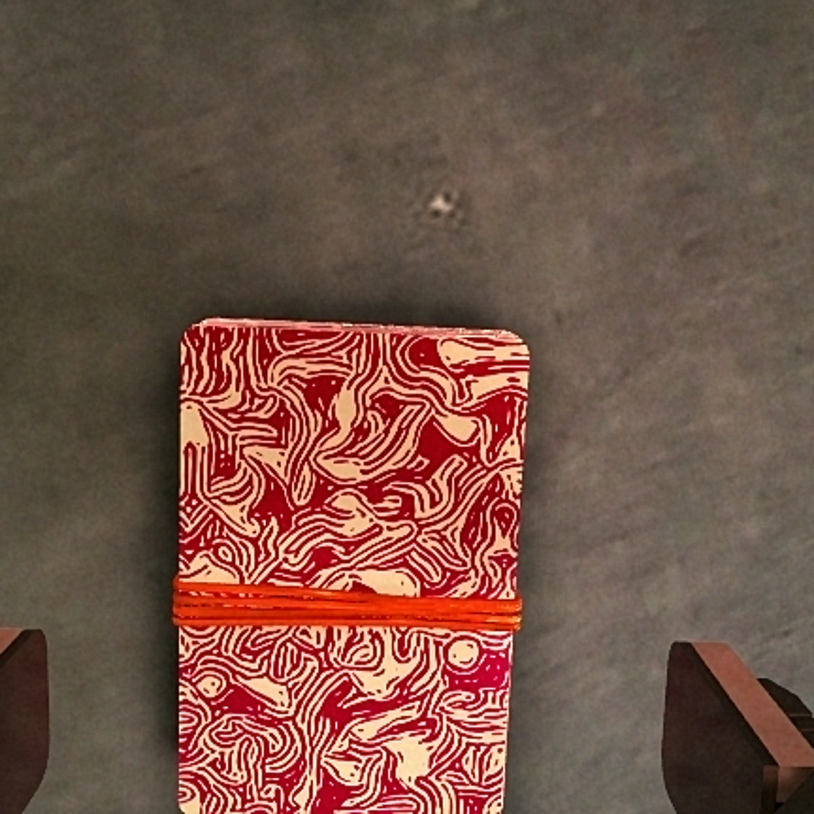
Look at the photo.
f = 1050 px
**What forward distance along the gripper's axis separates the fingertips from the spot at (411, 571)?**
0.033 metres

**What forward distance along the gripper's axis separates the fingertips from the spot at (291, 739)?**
0.033 metres

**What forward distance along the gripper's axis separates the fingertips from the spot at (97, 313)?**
0.047 metres

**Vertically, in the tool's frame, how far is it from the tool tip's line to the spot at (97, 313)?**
0.050 metres up

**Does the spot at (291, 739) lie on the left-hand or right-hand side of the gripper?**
left

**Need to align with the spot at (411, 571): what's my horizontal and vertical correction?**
0.008 metres right; 0.006 metres up

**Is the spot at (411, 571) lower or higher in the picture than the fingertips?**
higher

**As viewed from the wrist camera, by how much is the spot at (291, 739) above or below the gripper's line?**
0.025 metres down

